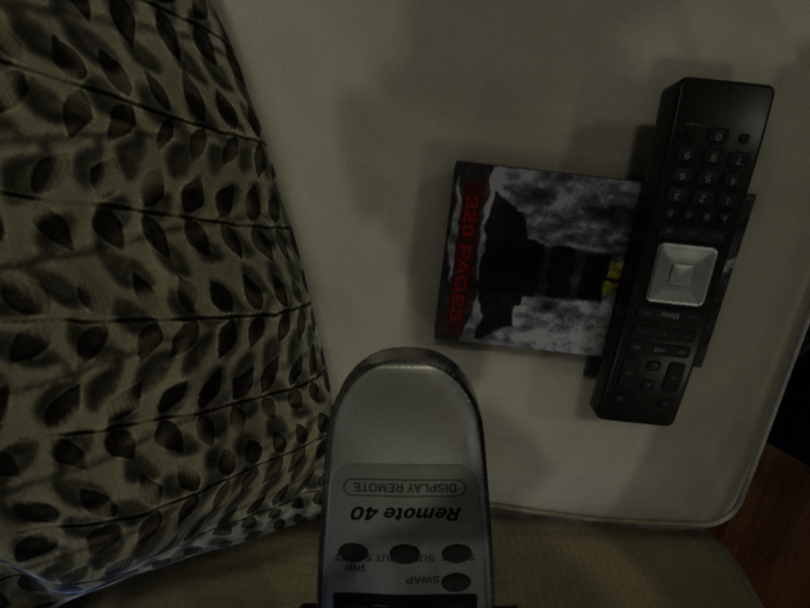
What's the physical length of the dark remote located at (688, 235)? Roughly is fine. 19 centimeters
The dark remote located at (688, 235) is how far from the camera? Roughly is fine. 23 centimeters
